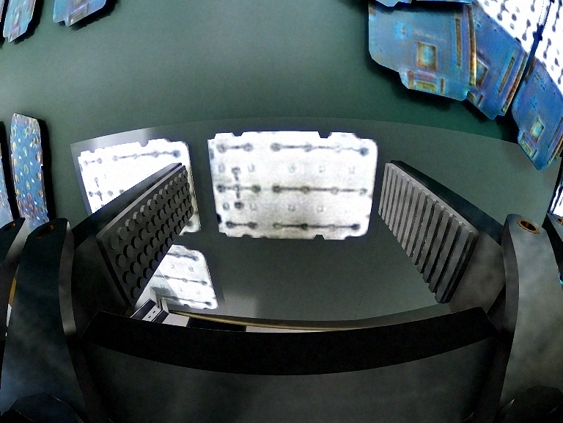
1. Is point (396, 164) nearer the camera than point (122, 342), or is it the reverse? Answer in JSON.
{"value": "point (122, 342)"}
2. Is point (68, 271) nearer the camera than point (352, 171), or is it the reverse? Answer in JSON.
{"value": "point (68, 271)"}
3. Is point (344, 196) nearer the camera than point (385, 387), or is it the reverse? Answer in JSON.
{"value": "point (385, 387)"}
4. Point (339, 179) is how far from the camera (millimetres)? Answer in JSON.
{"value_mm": 98}
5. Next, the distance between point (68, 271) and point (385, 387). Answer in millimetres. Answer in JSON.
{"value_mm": 45}
